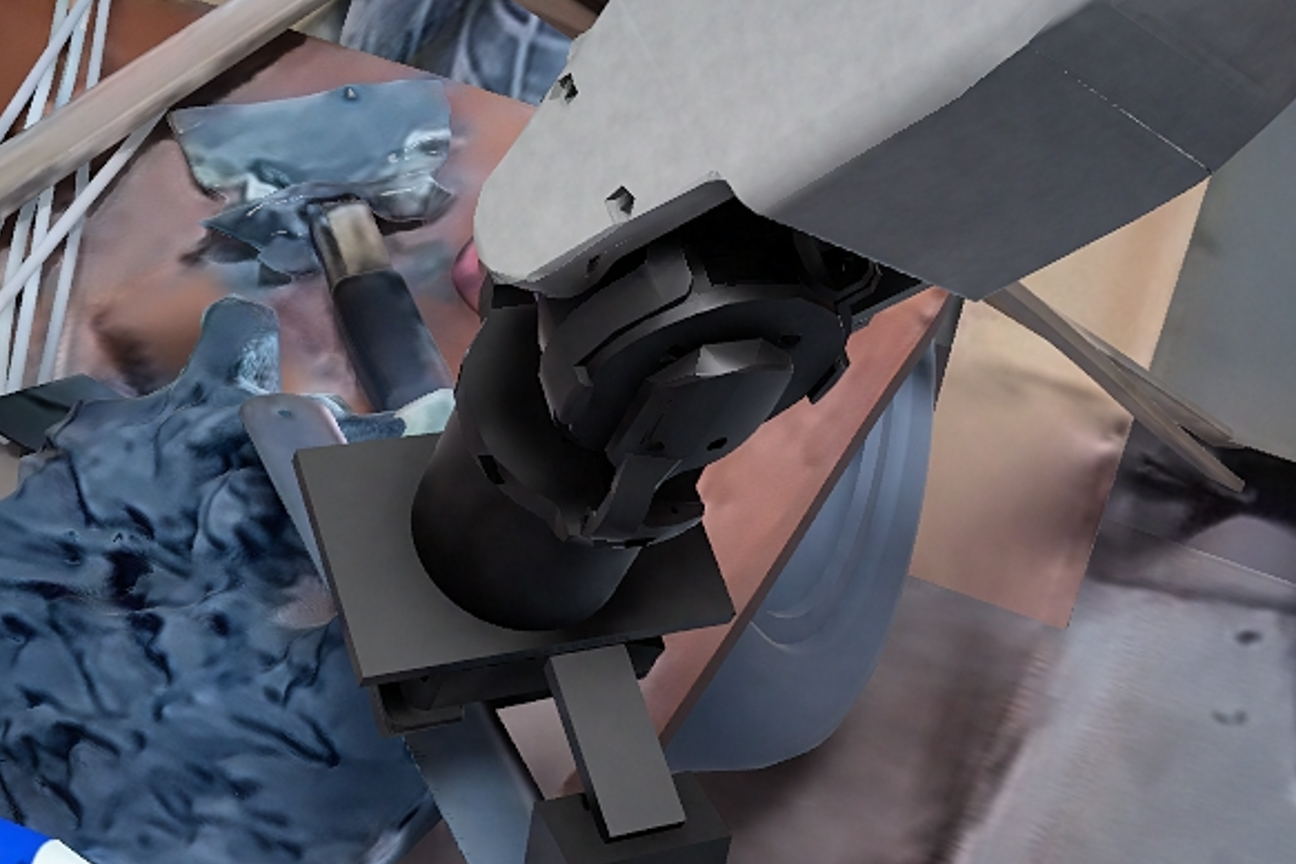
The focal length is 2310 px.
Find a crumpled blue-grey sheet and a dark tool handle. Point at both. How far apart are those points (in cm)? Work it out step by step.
Crumpled blue-grey sheet: at (410, 129), depth ≈ 106.7 cm
Dark tool handle: at (336, 232), depth ≈ 97.6 cm
Offset in the image plane ≈ 6.1 cm
Depth offset = 106.7 − 97.6 = 9.1 cm
Straight-line distance = √(offset in the image plane² + depth offset²) = √(6.1² + 9.1²) = 11.0 cm
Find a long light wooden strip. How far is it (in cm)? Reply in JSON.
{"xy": [1, 189], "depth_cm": 97.1}
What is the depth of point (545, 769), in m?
0.787
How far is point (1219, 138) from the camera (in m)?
0.458
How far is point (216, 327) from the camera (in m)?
0.838
